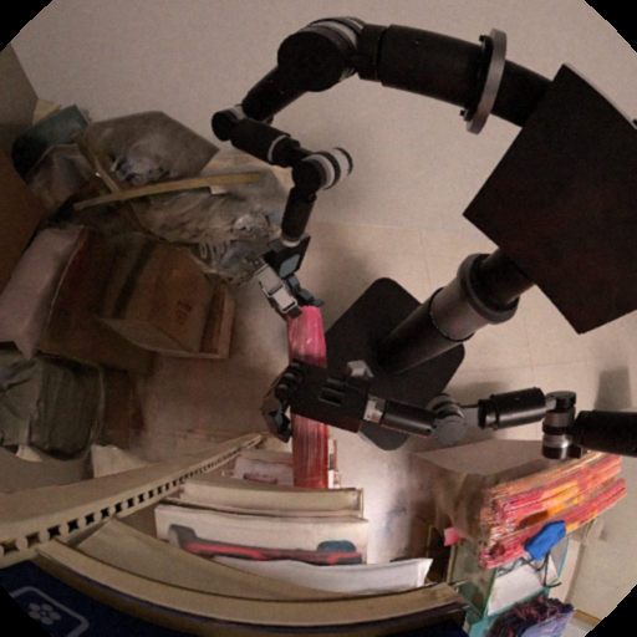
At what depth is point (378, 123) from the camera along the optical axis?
1119mm

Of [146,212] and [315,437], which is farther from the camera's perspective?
[146,212]

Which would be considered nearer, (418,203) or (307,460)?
(307,460)

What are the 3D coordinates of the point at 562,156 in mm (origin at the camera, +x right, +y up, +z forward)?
(275, 183, 200)

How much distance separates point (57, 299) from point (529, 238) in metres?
1.25

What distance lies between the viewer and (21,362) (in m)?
0.58

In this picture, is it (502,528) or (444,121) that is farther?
(444,121)

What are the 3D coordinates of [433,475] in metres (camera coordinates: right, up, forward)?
(0.524, -0.716, 1.092)

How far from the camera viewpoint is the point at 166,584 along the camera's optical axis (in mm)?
104

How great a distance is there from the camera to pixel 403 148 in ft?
4.11

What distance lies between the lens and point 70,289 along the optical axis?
0.72 m

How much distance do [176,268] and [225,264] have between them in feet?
0.82

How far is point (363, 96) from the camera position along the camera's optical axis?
979mm

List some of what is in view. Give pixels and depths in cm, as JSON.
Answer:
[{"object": "brown carton", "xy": [212, 335], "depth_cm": 125.7}, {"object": "wooden lath", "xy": [147, 190], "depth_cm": 68.1}, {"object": "blue cloth", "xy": [546, 533], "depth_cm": 49.9}, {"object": "brown cardboard box", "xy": [148, 285], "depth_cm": 87.9}]

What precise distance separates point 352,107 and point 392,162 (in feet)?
1.35

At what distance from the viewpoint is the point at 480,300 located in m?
0.50

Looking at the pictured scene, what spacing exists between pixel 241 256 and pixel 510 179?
1.03 metres

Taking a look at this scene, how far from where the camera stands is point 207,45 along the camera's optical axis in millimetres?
693
